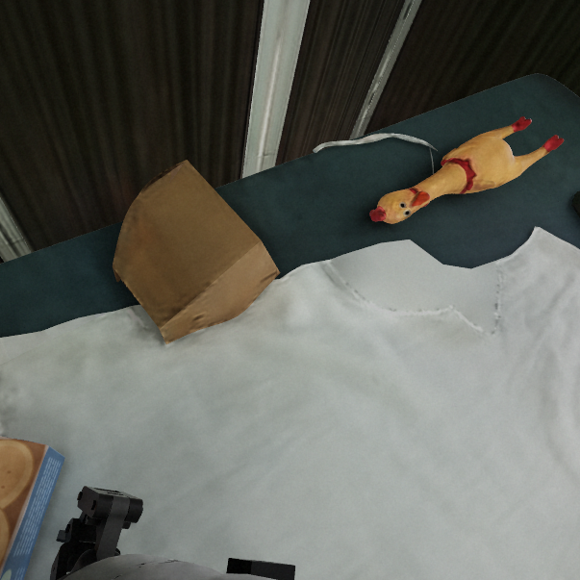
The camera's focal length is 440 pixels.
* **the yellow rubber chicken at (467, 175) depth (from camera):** 55 cm
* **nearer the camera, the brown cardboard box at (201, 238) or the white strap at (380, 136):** the brown cardboard box
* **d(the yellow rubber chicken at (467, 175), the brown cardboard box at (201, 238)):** 35 cm
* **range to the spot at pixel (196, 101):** 73 cm
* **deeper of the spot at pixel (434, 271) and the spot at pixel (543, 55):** the spot at pixel (543, 55)
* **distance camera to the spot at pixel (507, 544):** 38 cm
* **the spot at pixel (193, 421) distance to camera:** 38 cm
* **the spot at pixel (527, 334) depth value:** 50 cm
